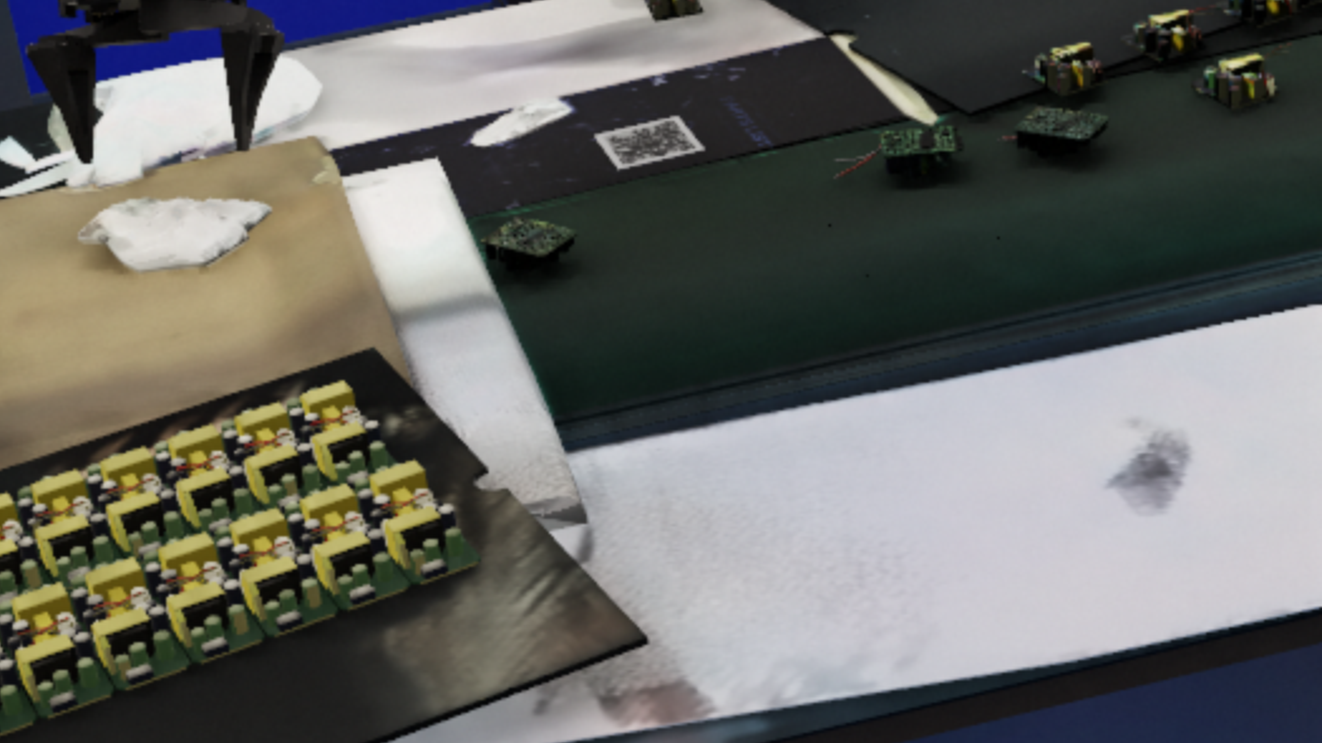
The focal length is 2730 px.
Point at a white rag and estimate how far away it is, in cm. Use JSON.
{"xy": [180, 235], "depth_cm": 166.2}
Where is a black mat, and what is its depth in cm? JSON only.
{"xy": [734, 112], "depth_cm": 176.3}
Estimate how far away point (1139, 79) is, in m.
1.730
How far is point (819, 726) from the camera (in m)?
1.191
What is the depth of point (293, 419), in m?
1.402
